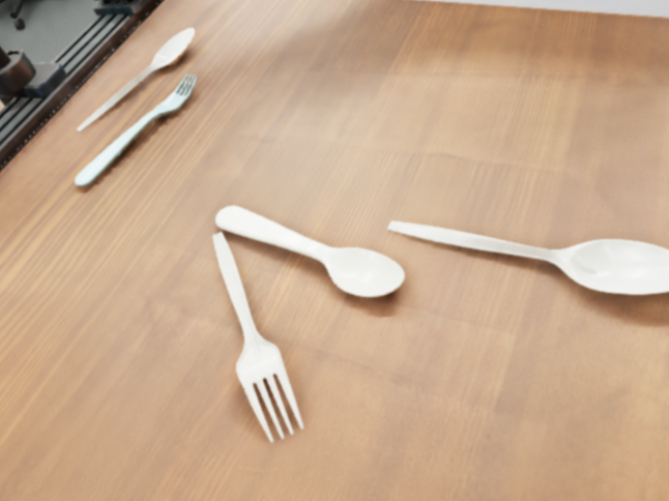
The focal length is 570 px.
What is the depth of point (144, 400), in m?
0.351
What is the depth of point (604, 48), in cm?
43.3
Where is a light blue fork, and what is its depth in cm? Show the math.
Pixel: (99, 164)
Edge pixels: (80, 186), (197, 77)
Size in pixels = sqrt((197 - 80)**2 + (186 - 77)**2) = 160 px
Real size ~ 15.6 cm
Depth = focal length * real size / size in pixels = 570 * 15.6 / 160 = 55.6 cm
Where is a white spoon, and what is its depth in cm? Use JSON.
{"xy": [626, 276], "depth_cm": 30.7}
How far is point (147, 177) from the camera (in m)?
0.500
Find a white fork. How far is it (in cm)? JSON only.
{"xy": [264, 355], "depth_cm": 32.8}
